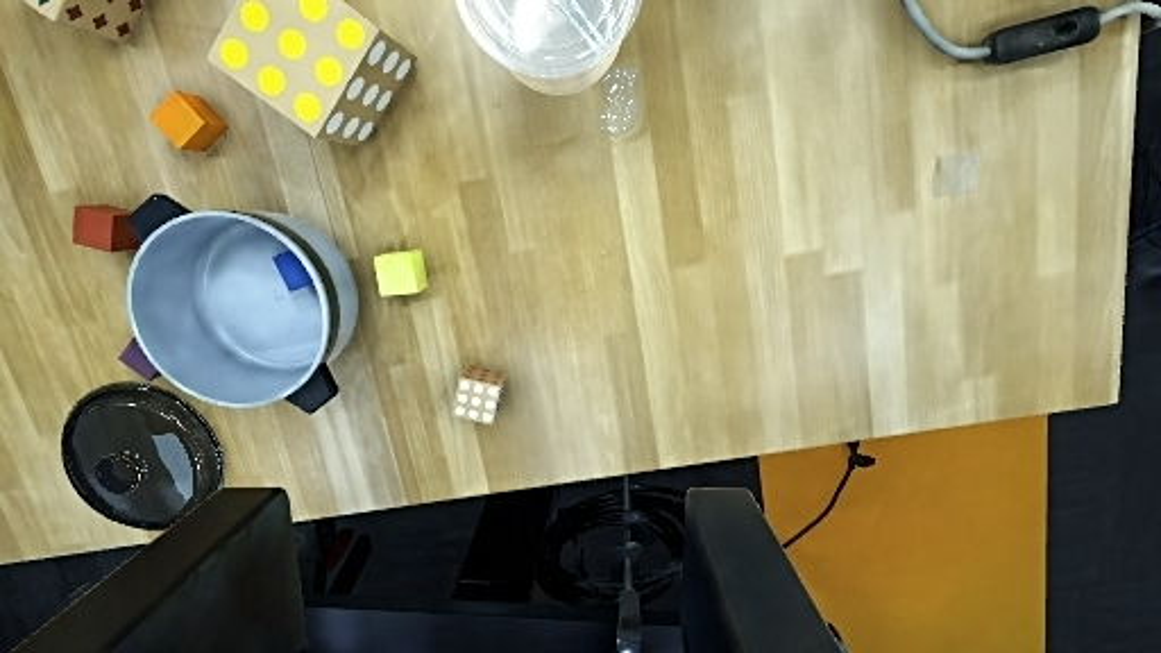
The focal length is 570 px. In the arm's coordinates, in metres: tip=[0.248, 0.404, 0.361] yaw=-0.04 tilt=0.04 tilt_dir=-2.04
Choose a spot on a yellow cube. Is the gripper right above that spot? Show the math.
Yellow cube: at (395, 270)
Going straight down, the gripper lands at: (572, 253)
Offset right in the picture: about -0.117 m
Offset up in the picture: about -0.009 m
Picture right, in the arm's axes = (cos(yaw), sin(yaw)) = (cos(-0.04), sin(-0.04)) = (0.999, -0.040)
Picture up, in the arm's axes = (-sin(yaw), cos(yaw)) = (0.040, 0.999)
Move = offset right * picture right + offset up * picture up = -0.117 * (0.999, -0.040) + (-0.009) * (0.040, 0.999) = (-0.117, -0.004) m
Goal = tip + move = (0.248, 0.404) + (-0.117, -0.004) = (0.131, 0.400) m
Distance to move = sqrt((-0.117)^2 + (-0.004)^2) = 0.117 m
Lined up (within 0.02 m)? 0.117 >= 0.02, so no
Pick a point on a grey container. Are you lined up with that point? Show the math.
Grey container: at (234, 314)
Going straight down, the gripper lands at: (572, 253)
Offset right in the picture: about -0.244 m
Offset up in the picture: about -0.043 m
Picture right, in the arm's axes = (cos(yaw), sin(yaw)) = (cos(-0.04), sin(-0.04)) = (0.999, -0.040)
Picture up, in the arm's axes = (-sin(yaw), cos(yaw)) = (0.040, 0.999)
Move = offset right * picture right + offset up * picture up = -0.244 * (0.999, -0.040) + (-0.043) * (0.040, 0.999) = (-0.245, -0.033) m
Goal = tip + move = (0.248, 0.404) + (-0.245, -0.033) = (0.003, 0.371) m
Distance to move = sqrt((-0.245)^2 + (-0.033)^2) = 0.247 m
Lined up (within 0.02 m)? 0.247 >= 0.02, so no
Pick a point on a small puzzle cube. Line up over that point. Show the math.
Small puzzle cube: at (472, 404)
Going straight down, the gripper lands at: (572, 253)
Offset right in the picture: about -0.069 m
Offset up in the picture: about -0.102 m
Picture right, in the arm's axes = (cos(yaw), sin(yaw)) = (cos(-0.04), sin(-0.04)) = (0.999, -0.040)
Picture up, in the arm's axes = (-sin(yaw), cos(yaw)) = (0.040, 0.999)
Move = offset right * picture right + offset up * picture up = -0.069 * (0.999, -0.040) + (-0.102) * (0.040, 0.999) = (-0.073, -0.099) m
Goal = tip + move = (0.248, 0.404) + (-0.073, -0.099) = (0.175, 0.305) m
Distance to move = sqrt((-0.073)^2 + (-0.099)^2) = 0.123 m
Lined up before the move (within 0.02 m)? 0.123 >= 0.02, so no
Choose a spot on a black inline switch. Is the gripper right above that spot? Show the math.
Black inline switch: at (1001, 41)
Going straight down, the gripper lands at: (572, 253)
Offset right in the picture: about 0.264 m
Offset up in the picture: about 0.131 m
Picture right, in the arm's axes = (cos(yaw), sin(yaw)) = (cos(-0.04), sin(-0.04)) = (0.999, -0.040)
Picture up, in the arm's axes = (-sin(yaw), cos(yaw)) = (0.040, 0.999)
Move = offset right * picture right + offset up * picture up = 0.264 * (0.999, -0.040) + 0.131 * (0.040, 0.999) = (0.269, 0.120) m
Goal = tip + move = (0.248, 0.404) + (0.269, 0.120) = (0.517, 0.524) m
Distance to move = sqrt(0.269^2 + 0.120^2) = 0.295 m
Lined up (within 0.02 m)? 0.295 >= 0.02, so no
